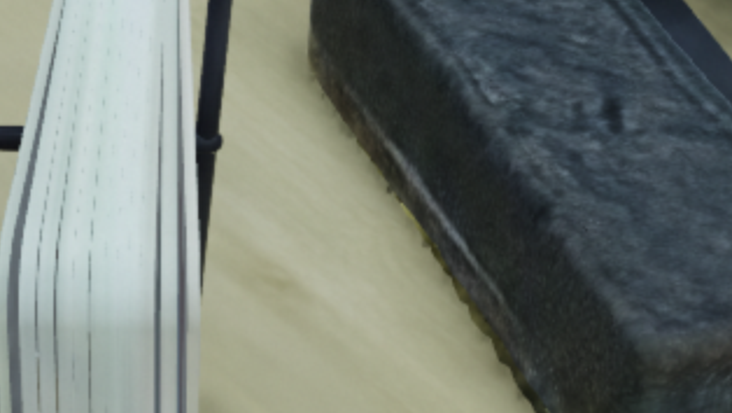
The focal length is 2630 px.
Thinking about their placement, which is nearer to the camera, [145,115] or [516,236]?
[145,115]

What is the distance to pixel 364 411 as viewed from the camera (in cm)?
41.9

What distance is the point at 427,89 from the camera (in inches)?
17.50

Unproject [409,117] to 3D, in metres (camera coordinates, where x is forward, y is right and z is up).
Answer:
(0.451, 0.007, 0.015)

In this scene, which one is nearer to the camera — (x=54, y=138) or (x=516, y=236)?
(x=54, y=138)

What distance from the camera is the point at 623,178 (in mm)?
423

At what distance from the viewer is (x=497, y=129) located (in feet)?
1.41

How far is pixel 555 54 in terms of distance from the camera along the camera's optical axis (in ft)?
1.47

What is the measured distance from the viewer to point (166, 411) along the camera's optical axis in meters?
0.30

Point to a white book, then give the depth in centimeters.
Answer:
[131, 227], 28.9 centimeters

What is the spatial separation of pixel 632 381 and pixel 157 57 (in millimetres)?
114

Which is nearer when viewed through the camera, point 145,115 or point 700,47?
point 145,115

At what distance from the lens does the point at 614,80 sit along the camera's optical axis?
44.4 centimetres

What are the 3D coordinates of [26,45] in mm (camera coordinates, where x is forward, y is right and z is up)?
(484, -62, 29)

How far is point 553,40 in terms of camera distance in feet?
1.48

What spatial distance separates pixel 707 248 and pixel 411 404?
0.05m

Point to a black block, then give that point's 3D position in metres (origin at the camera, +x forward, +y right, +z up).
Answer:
(551, 201), at (0.417, 0.029, 0.001)

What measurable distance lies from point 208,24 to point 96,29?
6.1 centimetres

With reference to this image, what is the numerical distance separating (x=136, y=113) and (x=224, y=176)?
0.16 meters
